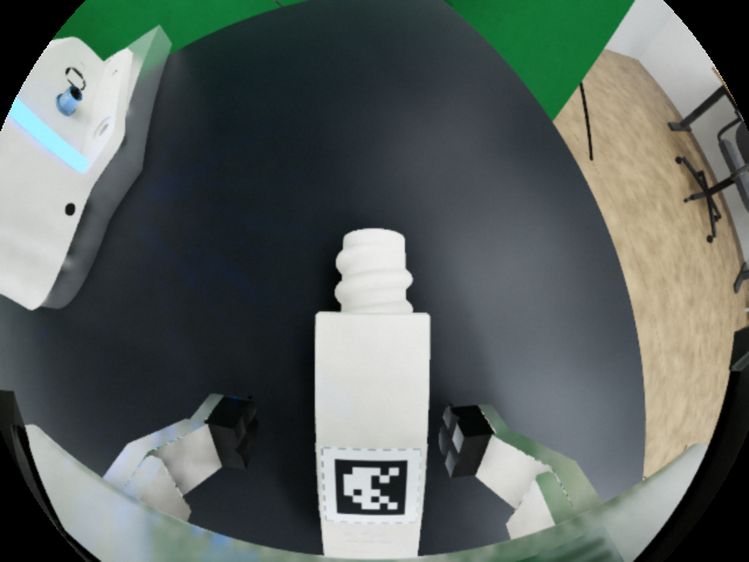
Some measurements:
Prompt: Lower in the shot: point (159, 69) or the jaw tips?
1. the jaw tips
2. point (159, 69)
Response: 1. the jaw tips

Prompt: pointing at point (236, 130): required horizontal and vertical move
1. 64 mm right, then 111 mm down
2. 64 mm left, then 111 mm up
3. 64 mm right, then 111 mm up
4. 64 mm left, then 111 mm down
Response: 2. 64 mm left, then 111 mm up

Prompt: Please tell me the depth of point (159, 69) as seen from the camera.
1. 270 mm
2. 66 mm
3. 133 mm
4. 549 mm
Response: 3. 133 mm

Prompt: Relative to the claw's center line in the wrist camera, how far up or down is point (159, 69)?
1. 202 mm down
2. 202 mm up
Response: 2. 202 mm up

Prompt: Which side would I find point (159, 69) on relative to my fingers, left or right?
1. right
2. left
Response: 2. left

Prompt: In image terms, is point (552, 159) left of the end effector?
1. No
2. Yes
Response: 1. No

